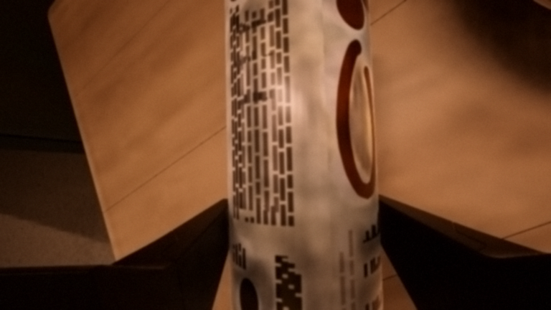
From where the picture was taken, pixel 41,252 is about 110.0 centimetres away.
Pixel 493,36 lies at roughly 13.7 centimetres from the camera.
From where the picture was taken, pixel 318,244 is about 7.5 centimetres away.
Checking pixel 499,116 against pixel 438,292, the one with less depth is pixel 438,292.
